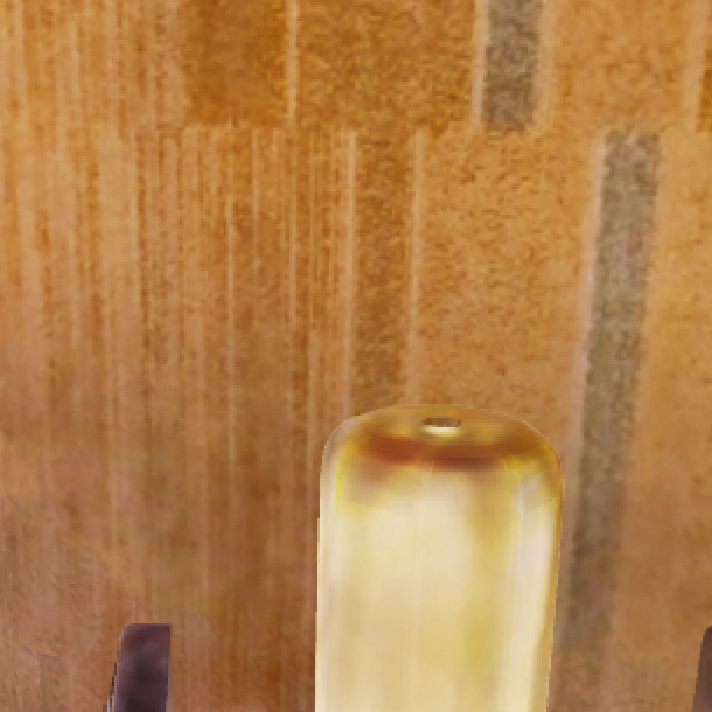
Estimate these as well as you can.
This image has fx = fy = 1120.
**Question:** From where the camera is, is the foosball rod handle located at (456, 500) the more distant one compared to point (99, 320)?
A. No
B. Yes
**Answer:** A

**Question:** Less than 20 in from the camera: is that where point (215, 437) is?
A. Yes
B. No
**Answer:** B

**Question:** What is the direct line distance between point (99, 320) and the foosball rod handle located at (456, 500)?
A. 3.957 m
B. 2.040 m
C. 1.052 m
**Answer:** C

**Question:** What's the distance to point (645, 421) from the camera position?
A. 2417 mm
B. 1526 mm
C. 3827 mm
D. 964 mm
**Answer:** D

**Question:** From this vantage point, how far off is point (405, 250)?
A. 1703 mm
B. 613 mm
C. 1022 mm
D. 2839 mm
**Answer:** C

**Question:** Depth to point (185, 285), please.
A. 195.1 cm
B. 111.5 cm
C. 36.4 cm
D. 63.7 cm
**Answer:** B

